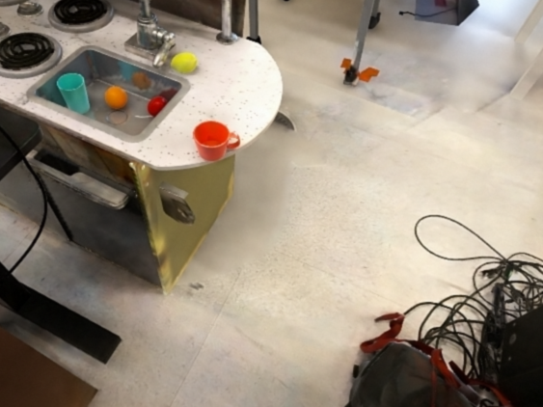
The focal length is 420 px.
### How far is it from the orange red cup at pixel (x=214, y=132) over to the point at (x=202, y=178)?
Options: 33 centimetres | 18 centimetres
33 centimetres

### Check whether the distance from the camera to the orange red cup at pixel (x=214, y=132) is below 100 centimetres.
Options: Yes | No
Yes

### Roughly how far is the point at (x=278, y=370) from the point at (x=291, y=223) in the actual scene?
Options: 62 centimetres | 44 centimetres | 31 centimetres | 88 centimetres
44 centimetres

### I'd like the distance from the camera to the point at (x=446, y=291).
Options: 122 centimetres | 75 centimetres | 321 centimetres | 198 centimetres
122 centimetres

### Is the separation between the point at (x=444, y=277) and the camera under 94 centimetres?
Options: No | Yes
No

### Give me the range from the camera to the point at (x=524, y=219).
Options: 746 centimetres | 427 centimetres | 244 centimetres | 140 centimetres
140 centimetres

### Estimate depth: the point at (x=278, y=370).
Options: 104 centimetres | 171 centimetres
104 centimetres

